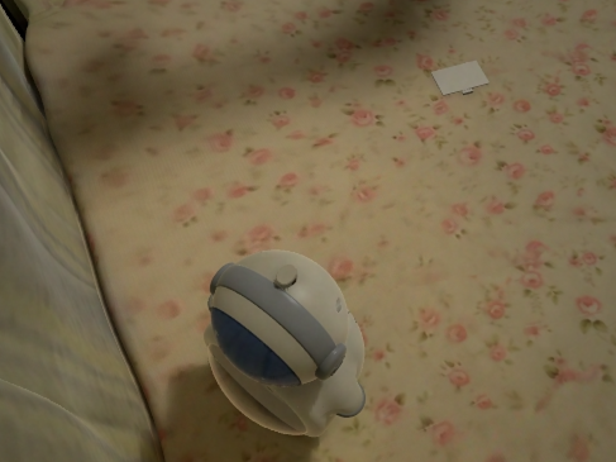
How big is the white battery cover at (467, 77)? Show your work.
Real size ≈ 5.6 cm
Opposite edges: (437, 86), (484, 73)
Apparent size = √((484 - 437)² + (86 - 73)²) = 49 px
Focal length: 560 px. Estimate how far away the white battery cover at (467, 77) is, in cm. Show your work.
Depth = focal length × real size / apparent size = 560 × 5.6 / 49 = 64.0 cm
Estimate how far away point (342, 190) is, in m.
0.581
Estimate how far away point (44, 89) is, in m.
0.686
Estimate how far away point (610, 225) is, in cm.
53.8
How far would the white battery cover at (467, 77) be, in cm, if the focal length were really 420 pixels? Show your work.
Depth = focal length × real size / apparent size = 420 × 5.6 / 49 = 48.0 cm
